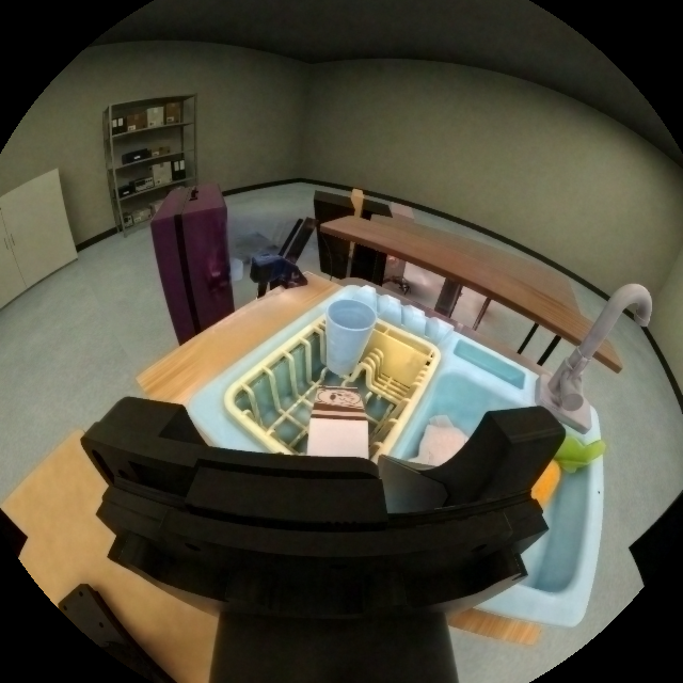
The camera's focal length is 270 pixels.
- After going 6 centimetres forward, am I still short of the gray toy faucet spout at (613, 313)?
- no
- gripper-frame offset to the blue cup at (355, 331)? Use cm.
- You'd move 2.1 centimetres right, 4.0 centimetres up and 10.5 centimetres forward.
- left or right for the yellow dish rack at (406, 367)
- Easy: right.
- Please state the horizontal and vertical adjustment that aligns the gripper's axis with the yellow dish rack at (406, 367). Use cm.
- Go 7.7 centimetres right and 1.3 centimetres down.
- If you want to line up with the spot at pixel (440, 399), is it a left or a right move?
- For the spot at pixel (440, 399), it's right.
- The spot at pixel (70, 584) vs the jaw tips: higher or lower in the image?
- The spot at pixel (70, 584) is lower in the image.
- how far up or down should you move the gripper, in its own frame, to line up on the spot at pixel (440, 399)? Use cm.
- The TCP, moving up or down in gripper coordinates to center on the spot at pixel (440, 399), needs to go 4.9 centimetres down.
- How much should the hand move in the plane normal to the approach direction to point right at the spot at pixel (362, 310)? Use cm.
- In the tool frame, pointing the fingers straight at the spot at pixel (362, 310) calls for a shift of 3.0 centimetres right and 4.6 centimetres up.
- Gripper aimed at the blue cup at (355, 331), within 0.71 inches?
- no
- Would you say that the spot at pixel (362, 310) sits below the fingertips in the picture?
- No.
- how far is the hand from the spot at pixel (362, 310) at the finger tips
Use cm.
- About 15.7 centimetres.
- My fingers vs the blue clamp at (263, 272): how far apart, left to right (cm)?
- I'd say 11.7 centimetres left.
